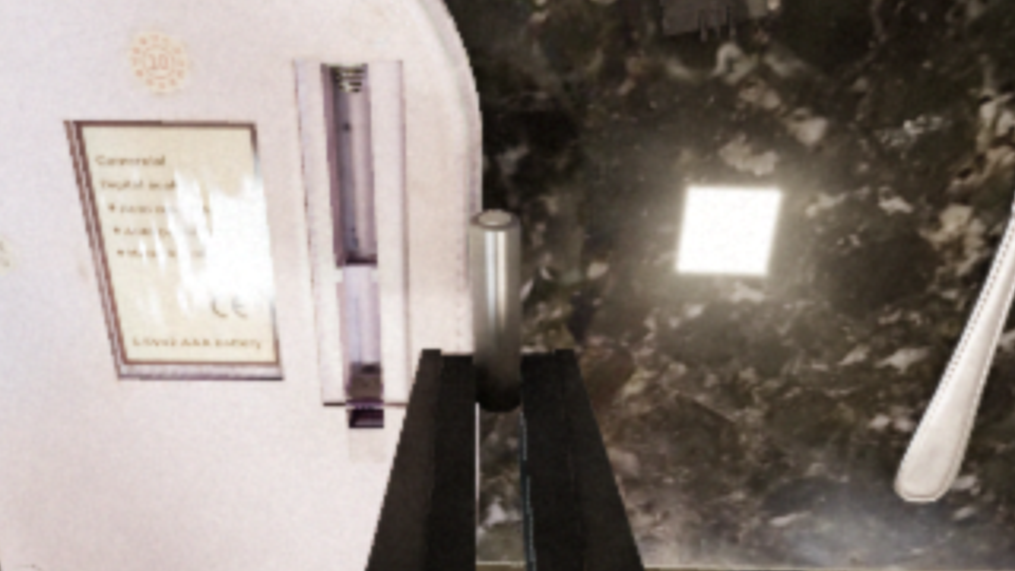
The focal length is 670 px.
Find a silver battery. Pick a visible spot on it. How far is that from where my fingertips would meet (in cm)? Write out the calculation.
Where the fingertips would meet: pixel (497, 399), depth: about 14.9 cm
Silver battery: pixel (496, 290), depth: about 13.2 cm
Ahead = object depth - fingertip depth = 13.2 - 14.9 = -1.7 cm
Right of the fingertips: about -0.1 cm
Down from the fingertips: about -2.6 cm
Total distance = sqrt(ahead^2 + right^2 + down^2) = sqrt((-1.7)^2 + (-0.1)^2 + (-2.6)^2) = 3.1 cm
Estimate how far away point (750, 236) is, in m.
0.215
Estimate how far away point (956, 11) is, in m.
0.191
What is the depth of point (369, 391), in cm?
19.6
